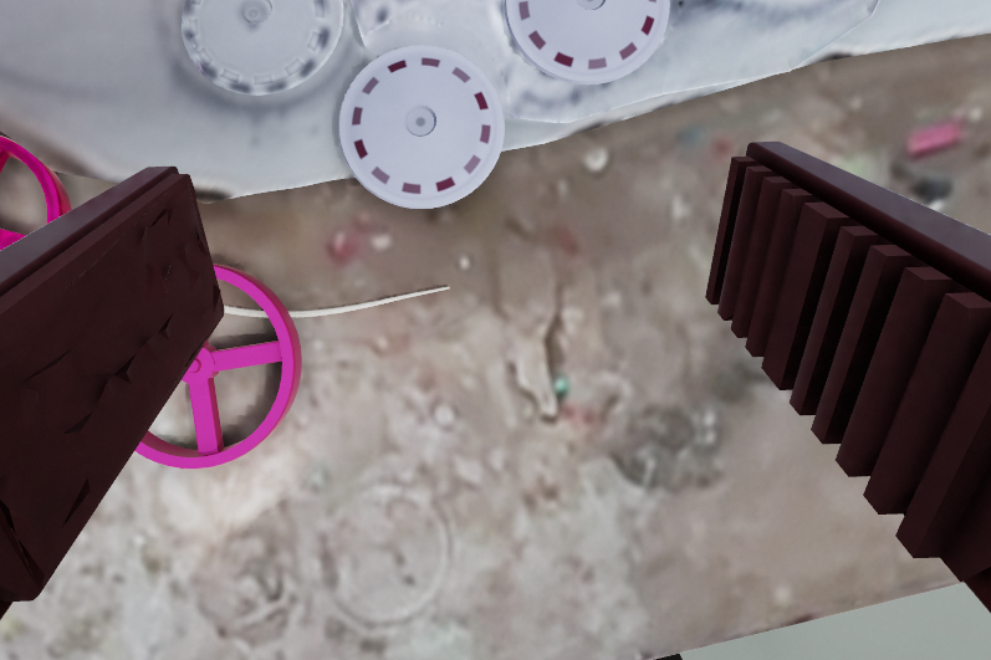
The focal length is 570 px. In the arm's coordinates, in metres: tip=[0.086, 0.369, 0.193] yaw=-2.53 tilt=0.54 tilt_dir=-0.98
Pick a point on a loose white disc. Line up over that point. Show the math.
Loose white disc: pixel (281, 26)
Spot straight below the gripper: (457, 276)
Gap right in the image ≈ -0.052 m
Gap up in the image ≈ 0.079 m
Image right, in the arm's axes = (cos(yaw), sin(yaw)) = (cos(-2.53), sin(-2.53)) = (-0.819, -0.574)
Image up, in the arm's axes = (-sin(yaw), cos(yaw)) = (0.574, -0.819)
Move = gap right × image right + gap up × image up = -0.052 × (-0.819, -0.574) + 0.079 × (0.574, -0.819) = (0.088, -0.035) m
Target = tip + move = (0.086, 0.369) + (0.088, -0.035) = (0.174, 0.334) m
Distance to move = √(0.088² + (-0.035)²) = 0.095 m
Lined up already (within 0.02 m)? 0.095 ≥ 0.02, so no
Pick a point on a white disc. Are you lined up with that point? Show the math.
White disc: pixel (425, 122)
Spot straight below the gripper: (457, 276)
Gap right in the image ≈ -0.008 m
Gap up in the image ≈ 0.047 m
Image right, in the arm's axes = (cos(yaw), sin(yaw)) = (cos(-2.53), sin(-2.53)) = (-0.819, -0.574)
Image up, in the arm's axes = (-sin(yaw), cos(yaw)) = (0.574, -0.819)
Move = gap right × image right + gap up × image up = -0.008 × (-0.819, -0.574) + 0.047 × (0.574, -0.819) = (0.034, -0.034) m
Target = tip + move = (0.086, 0.369) + (0.034, -0.034) = (0.120, 0.335) m
Distance to move = √(0.034² + (-0.034)²) = 0.048 m
Lined up (within 0.02 m)? 0.048 ≥ 0.02, so no
